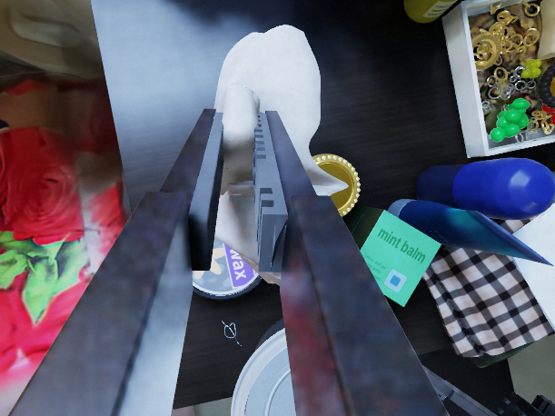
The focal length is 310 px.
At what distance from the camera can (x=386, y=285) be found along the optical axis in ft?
0.713

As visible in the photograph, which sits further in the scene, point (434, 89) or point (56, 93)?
point (56, 93)

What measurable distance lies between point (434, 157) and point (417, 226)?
3.56 inches

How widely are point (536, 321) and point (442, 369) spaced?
0.457m

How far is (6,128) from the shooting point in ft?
1.441

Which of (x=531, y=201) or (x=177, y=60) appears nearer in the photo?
(x=531, y=201)

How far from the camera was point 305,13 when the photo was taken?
277mm

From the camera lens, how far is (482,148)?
282 mm

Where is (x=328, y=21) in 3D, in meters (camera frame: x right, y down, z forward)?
(0.046, -0.174, 0.280)

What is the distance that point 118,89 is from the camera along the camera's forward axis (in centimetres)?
26.2

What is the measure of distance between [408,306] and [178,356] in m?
0.309

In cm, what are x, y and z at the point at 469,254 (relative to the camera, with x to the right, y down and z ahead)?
(17.1, 4.1, 29.9)

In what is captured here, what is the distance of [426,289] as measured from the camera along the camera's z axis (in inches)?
12.25

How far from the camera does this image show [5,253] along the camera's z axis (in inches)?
17.98

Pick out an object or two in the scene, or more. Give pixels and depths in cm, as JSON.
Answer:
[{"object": "blue squeeze tube", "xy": [475, 230], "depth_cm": 20.1}]

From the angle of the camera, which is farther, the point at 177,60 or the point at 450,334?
the point at 450,334

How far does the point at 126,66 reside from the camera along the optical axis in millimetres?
261

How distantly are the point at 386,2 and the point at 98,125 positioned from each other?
21.13 inches
